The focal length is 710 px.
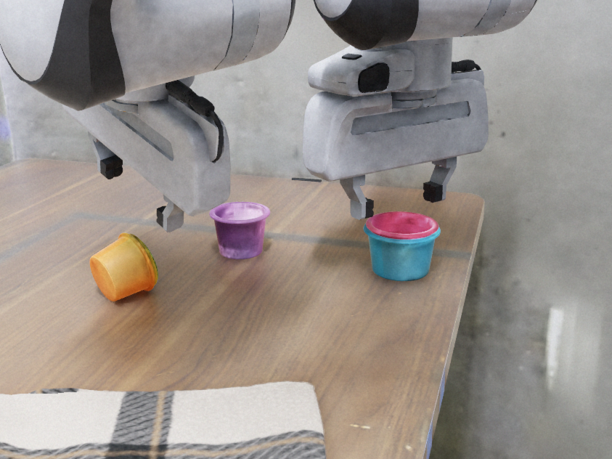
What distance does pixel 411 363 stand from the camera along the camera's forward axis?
0.562 meters

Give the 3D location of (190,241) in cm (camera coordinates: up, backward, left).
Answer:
(-1.3, -80.3, 13.1)

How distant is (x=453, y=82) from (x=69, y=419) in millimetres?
447

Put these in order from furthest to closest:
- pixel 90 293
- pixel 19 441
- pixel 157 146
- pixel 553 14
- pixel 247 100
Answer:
pixel 247 100
pixel 553 14
pixel 90 293
pixel 157 146
pixel 19 441

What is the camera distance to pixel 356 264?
74.0 cm

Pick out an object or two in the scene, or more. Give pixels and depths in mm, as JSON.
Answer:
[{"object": "purple stacking cup", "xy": [243, 227], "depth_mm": 734}, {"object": "pink stacking cup", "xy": [389, 222], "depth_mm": 738}, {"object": "orange stacking cup", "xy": [115, 279], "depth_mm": 634}]

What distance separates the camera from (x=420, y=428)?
1.593ft

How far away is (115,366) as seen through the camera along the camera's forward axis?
556 millimetres

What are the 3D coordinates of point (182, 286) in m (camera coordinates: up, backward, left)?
(-0.055, -0.692, 0.121)

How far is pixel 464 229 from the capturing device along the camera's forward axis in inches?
32.84

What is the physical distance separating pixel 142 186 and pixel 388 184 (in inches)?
13.68

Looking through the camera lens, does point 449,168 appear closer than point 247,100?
Yes

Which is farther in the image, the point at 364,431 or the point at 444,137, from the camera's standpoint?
the point at 444,137

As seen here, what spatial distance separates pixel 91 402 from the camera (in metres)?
0.500

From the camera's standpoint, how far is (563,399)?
1017mm

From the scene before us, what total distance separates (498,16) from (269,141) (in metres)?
0.529

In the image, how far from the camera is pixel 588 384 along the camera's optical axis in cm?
99.9

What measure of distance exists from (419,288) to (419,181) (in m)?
0.318
